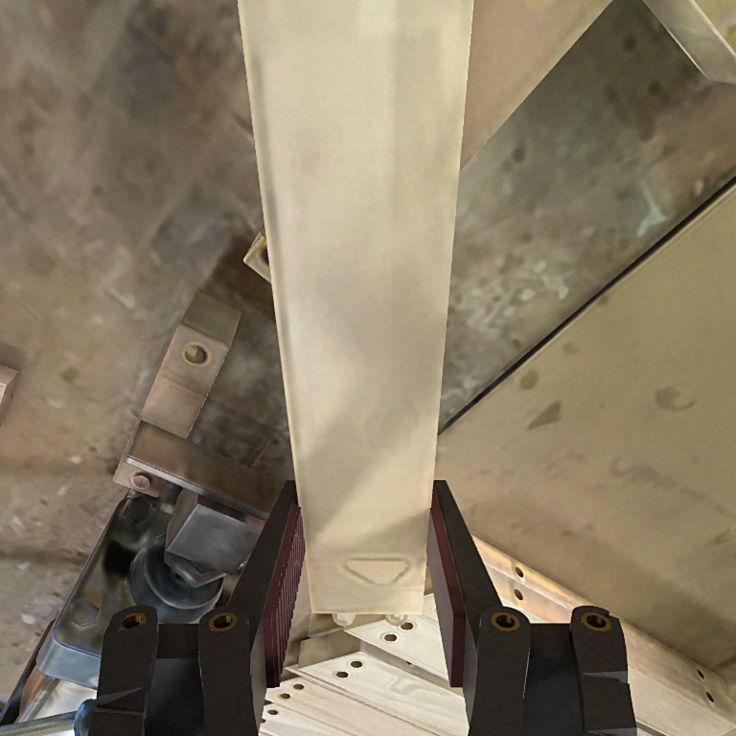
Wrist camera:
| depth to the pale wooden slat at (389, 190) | 122 mm |
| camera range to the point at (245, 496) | 277 mm |
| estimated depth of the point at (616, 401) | 306 mm |
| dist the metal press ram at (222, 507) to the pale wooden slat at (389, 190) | 199 mm |
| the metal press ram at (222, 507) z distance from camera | 272 mm |
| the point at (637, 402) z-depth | 307 mm |
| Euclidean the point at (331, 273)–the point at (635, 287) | 194 mm |
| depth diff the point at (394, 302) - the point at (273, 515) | -38 mm |
